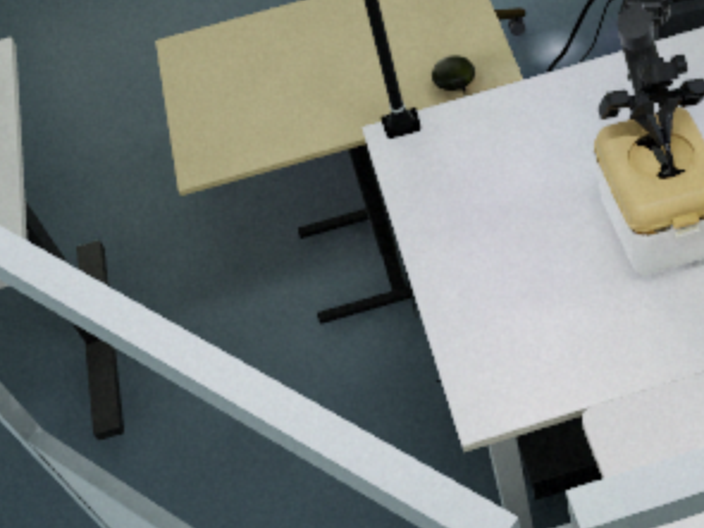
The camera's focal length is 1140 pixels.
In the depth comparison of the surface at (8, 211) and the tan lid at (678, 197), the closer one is the tan lid at (678, 197).
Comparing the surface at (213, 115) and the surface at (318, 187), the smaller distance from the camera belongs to the surface at (213, 115).
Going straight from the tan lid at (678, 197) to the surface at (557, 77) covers 0.58 m.
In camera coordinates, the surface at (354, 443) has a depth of 0.79 m.
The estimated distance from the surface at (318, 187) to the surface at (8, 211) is 1.08 m.
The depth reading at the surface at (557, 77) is 2.39 m.
